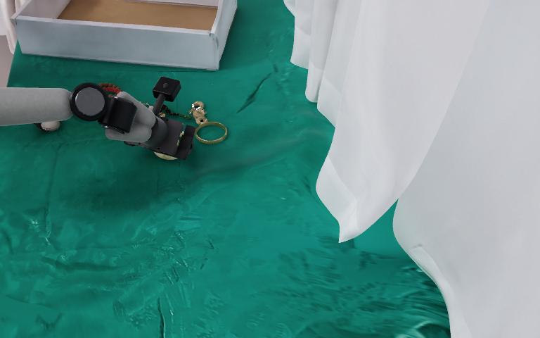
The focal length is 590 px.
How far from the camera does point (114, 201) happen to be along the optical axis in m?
1.104

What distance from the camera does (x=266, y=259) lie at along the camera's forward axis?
1003 millimetres

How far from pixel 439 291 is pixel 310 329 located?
0.229 m

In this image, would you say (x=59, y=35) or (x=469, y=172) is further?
(x=59, y=35)

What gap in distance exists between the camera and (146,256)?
1.007m

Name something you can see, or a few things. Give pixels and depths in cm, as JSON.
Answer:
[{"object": "gold bangle", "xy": [200, 140], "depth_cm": 123.7}, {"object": "gold jewellery", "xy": [200, 115], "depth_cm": 129.6}]

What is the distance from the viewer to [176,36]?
1.379 meters

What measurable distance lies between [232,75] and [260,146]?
0.909ft

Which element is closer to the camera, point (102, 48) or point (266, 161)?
point (266, 161)

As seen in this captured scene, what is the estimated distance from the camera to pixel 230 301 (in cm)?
93.8

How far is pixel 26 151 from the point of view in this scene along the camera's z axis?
47.46 inches

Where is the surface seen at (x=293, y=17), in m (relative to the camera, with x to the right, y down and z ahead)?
(0.066, -0.423, 1.642)

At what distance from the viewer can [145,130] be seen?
1.055 metres

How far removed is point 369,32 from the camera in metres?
0.765

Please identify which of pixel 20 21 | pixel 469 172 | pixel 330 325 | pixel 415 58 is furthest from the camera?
pixel 20 21

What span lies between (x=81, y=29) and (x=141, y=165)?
43.4cm

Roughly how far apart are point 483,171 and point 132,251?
594 millimetres

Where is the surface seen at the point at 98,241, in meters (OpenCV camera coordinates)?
(-0.300, 0.127, 1.025)
